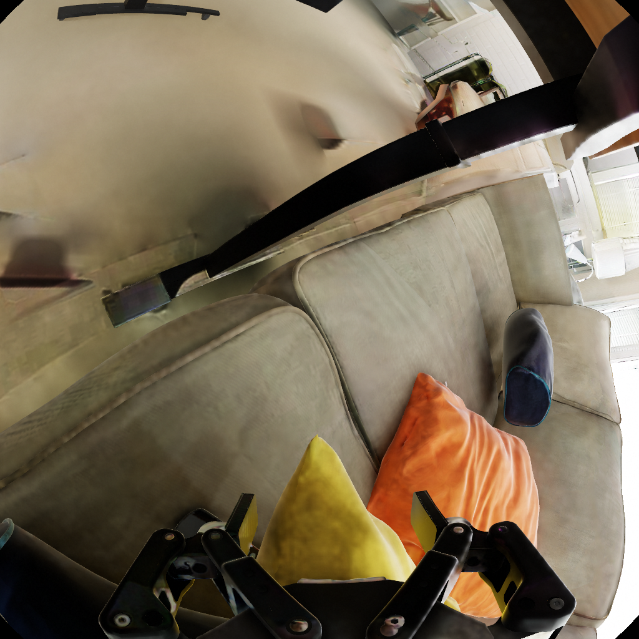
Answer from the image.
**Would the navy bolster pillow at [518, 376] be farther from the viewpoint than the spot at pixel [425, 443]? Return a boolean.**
True

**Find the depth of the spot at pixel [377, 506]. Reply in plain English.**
The spot at pixel [377, 506] has a depth from the camera of 34.2 centimetres.

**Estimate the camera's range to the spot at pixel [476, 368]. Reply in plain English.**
The spot at pixel [476, 368] lies at roughly 61.0 centimetres from the camera.

